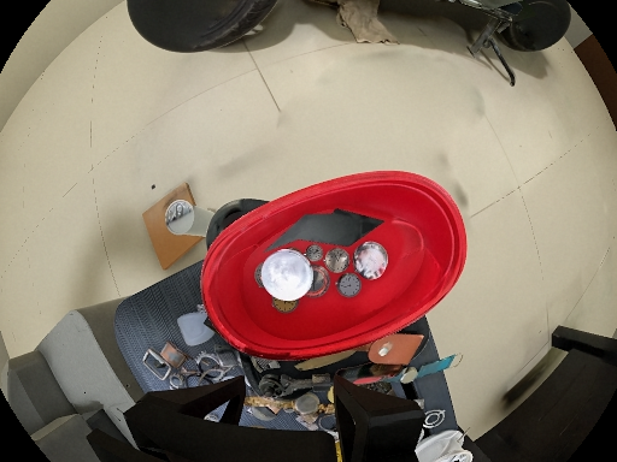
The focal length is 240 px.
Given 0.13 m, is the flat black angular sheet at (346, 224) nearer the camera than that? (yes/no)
no
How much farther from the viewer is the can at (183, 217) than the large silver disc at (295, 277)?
The extra depth of the can at (183, 217) over the large silver disc at (295, 277) is 0.177 m.
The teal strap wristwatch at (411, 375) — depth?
The depth of the teal strap wristwatch at (411, 375) is 0.229 m.
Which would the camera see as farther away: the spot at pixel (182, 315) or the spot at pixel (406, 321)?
Given the spot at pixel (182, 315) and the spot at pixel (406, 321), the farther one from the lens is the spot at pixel (182, 315).
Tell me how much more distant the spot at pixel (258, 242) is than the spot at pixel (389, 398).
Depth-wise, the spot at pixel (258, 242) exceeds the spot at pixel (389, 398) by 0.155 m.
